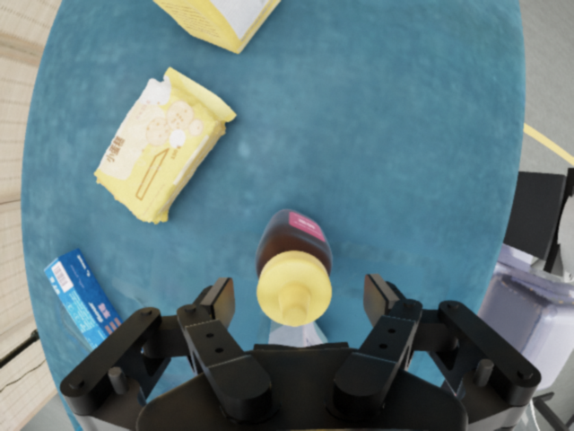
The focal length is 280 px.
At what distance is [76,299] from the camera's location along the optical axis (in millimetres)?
267

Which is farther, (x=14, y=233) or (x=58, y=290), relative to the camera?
(x=14, y=233)

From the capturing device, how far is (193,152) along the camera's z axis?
23.3 centimetres

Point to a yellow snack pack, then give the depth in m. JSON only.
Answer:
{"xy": [169, 111], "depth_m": 0.223}

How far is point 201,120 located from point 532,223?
1.676ft

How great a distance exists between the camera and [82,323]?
0.274 meters

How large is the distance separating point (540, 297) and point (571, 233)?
139mm

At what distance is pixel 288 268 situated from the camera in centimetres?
14.1

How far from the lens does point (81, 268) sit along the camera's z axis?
0.290m

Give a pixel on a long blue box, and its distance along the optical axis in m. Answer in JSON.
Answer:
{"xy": [72, 265], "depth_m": 0.277}

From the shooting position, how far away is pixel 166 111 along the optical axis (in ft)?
0.729

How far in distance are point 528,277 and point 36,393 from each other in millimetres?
1760

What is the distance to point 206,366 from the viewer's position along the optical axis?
0.062m

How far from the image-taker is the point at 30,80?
0.512m

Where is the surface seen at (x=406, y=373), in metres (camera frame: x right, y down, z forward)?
(0.033, 0.044, 0.063)

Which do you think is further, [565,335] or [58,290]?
[565,335]

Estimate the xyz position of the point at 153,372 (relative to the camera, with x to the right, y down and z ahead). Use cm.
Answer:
(-5.2, 6.1, 8.7)

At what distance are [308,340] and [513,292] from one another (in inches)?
17.00

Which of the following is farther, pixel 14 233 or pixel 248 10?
pixel 14 233
